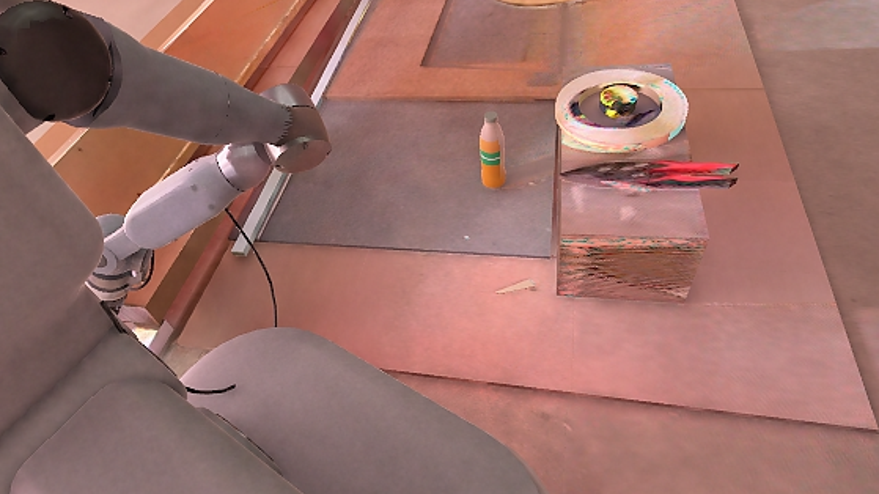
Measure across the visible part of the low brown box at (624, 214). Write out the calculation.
True span ≈ 24.1 cm
Opposite edges: (557, 214), (704, 214)
Span in pixels = 704 - 557 = 147 px
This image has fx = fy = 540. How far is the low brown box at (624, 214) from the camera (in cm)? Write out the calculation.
Depth = focal length * true span / span in pixels = 540 * 24.1 / 147 = 88.5 cm
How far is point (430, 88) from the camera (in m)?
1.57
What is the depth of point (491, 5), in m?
1.87
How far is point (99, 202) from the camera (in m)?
1.19
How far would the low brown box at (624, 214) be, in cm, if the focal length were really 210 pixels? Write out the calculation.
Depth = focal length * true span / span in pixels = 210 * 24.1 / 147 = 34.4 cm
